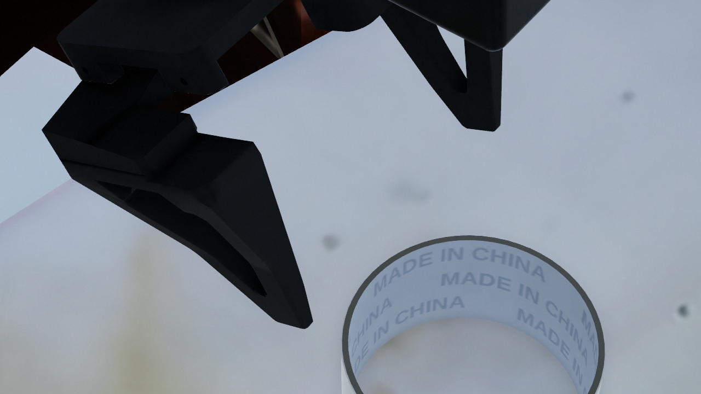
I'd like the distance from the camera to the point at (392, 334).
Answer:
55.9 cm
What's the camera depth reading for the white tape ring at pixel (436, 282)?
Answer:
54.6 cm
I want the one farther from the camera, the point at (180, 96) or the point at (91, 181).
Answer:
the point at (180, 96)
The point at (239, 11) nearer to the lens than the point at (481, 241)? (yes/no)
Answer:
yes
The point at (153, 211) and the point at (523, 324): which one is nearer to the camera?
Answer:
the point at (153, 211)
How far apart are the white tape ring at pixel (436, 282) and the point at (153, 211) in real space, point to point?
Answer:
12.0 cm
